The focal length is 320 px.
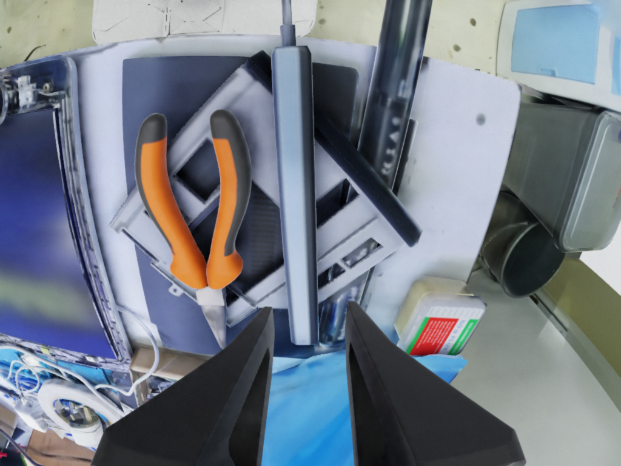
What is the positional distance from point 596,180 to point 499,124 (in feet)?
2.09

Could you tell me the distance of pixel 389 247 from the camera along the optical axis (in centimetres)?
18.8

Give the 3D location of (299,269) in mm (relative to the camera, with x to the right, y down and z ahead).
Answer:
(-6, 20, 171)

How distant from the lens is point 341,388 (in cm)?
20.7

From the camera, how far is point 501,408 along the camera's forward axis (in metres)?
0.75

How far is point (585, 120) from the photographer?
0.49 meters

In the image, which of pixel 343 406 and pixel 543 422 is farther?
pixel 543 422

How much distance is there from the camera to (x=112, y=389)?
0.884ft

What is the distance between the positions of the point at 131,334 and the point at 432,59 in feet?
0.99

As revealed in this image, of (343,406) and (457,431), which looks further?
(343,406)

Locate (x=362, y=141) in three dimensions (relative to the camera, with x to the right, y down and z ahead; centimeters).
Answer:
(2.8, -5.0, 16.9)

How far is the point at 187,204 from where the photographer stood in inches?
6.78

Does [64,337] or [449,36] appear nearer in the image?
[64,337]

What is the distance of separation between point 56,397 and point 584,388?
1.21m

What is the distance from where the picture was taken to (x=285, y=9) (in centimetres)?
11.2

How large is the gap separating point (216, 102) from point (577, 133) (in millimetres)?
779

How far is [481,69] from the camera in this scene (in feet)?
2.78
